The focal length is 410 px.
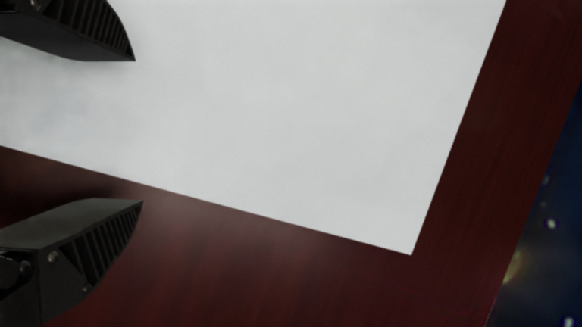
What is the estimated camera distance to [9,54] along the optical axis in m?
0.171

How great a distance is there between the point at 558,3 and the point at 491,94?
9.3 cm

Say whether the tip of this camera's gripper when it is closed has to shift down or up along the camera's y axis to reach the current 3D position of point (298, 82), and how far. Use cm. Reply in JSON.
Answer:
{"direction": "up", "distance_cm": 3.1}

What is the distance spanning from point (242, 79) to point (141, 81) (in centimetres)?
5.1

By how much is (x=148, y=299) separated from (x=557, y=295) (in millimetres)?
291

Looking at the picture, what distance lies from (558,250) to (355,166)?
0.186m

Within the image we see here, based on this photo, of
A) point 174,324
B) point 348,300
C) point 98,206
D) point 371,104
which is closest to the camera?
point 98,206

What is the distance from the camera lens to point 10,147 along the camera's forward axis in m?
0.177

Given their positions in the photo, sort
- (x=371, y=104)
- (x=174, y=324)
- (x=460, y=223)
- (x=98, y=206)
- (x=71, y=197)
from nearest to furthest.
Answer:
(x=98, y=206)
(x=71, y=197)
(x=174, y=324)
(x=371, y=104)
(x=460, y=223)

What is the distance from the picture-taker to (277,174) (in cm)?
23.4

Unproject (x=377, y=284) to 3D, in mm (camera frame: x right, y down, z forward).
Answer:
(60, 85, 283)

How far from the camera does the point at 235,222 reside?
0.230 metres

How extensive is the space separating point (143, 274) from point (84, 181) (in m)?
0.058

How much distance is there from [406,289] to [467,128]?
0.411ft

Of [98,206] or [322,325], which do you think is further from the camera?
[322,325]

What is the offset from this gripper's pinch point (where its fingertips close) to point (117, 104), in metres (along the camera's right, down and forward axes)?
(-0.006, -0.014, 0.014)

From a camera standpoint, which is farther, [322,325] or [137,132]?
[322,325]

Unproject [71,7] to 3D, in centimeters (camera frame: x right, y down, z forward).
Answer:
(-7.0, -5.0, 12.9)

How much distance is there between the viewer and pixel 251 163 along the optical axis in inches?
8.90

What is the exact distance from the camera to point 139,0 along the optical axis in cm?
18.8

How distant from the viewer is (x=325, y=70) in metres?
0.235

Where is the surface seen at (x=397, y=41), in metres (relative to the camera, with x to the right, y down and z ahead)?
(0.066, -0.076, 0.252)

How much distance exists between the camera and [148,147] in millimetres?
202

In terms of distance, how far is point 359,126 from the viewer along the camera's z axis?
252mm

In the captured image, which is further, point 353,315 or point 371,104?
point 353,315

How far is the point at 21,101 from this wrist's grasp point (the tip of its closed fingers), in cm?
4.3

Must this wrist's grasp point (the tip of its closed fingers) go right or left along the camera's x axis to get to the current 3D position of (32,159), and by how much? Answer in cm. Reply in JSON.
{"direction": "left", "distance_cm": 4.0}
